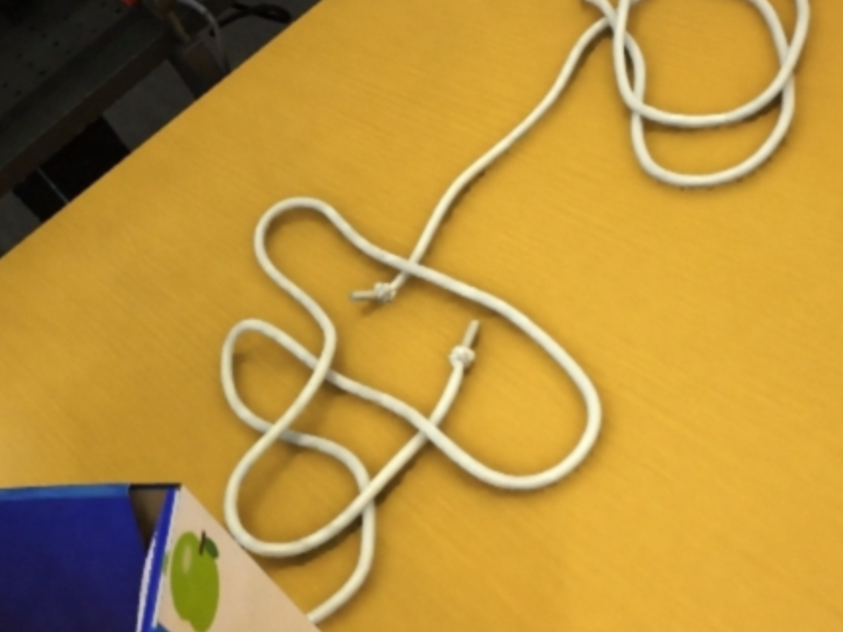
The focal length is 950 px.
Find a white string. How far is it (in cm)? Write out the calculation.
Pixel: (466, 357)
Edges: (225, 521), (475, 289)
Size in the image = √((475 - 225)² + (521 - 289)²) = 341 px
True size ≈ 17.0 cm
Distance from the camera = focal length · true size / size in the image = 950 · 17.0 / 341 = 47.4 cm
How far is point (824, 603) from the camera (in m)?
0.350
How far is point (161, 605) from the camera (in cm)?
17.6
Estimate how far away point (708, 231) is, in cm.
46.9
